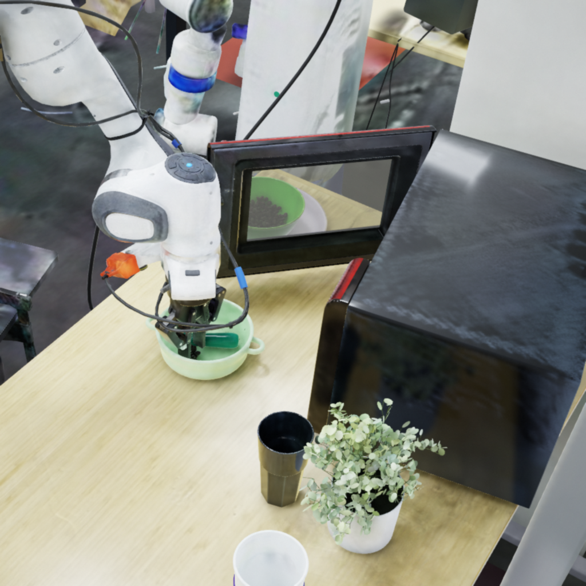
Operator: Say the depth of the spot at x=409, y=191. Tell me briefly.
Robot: That's 1.58m.
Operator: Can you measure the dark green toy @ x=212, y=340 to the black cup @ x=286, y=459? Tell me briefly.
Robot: My estimate is 0.35m.
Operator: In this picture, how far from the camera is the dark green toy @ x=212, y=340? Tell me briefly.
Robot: Depth: 1.69m.
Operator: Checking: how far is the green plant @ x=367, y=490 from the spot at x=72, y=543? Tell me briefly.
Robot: I'd say 0.41m.
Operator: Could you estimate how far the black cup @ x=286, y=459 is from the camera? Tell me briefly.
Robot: It's roughly 1.39m from the lens.
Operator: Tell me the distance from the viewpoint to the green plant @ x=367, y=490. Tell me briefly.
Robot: Looks like 1.31m.
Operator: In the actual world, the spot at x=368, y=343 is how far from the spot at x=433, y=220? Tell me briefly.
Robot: It comes to 0.24m.
